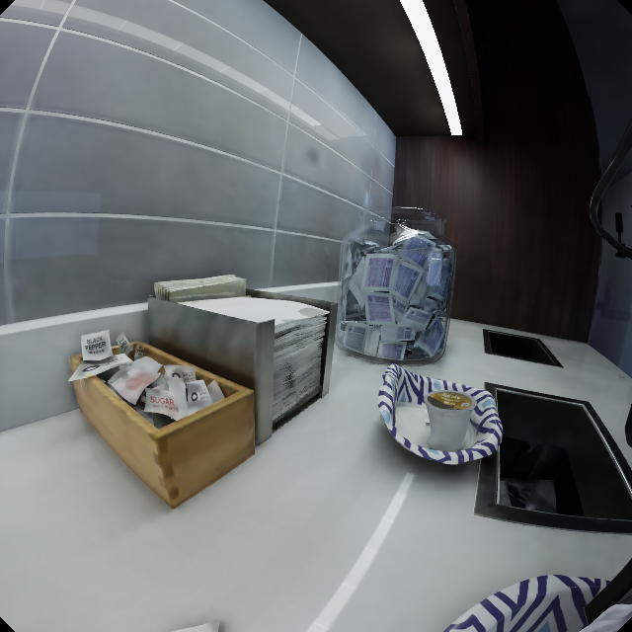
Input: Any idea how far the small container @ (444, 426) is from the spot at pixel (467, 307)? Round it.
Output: approx 78 cm
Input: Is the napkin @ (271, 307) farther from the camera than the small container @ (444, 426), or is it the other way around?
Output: The napkin is further away.
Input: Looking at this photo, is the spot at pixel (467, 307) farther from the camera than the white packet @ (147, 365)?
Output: Yes
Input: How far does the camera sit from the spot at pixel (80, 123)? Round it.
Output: I'd estimate 19 cm.
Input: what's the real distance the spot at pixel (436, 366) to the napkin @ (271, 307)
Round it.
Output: It comes to 31 cm.
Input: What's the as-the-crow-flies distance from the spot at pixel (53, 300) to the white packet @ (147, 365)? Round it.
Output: My estimate is 12 cm.
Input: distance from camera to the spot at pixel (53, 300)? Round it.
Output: Roughly 22 cm from the viewpoint.
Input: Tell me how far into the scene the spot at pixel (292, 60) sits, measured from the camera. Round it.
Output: That's 42 cm.
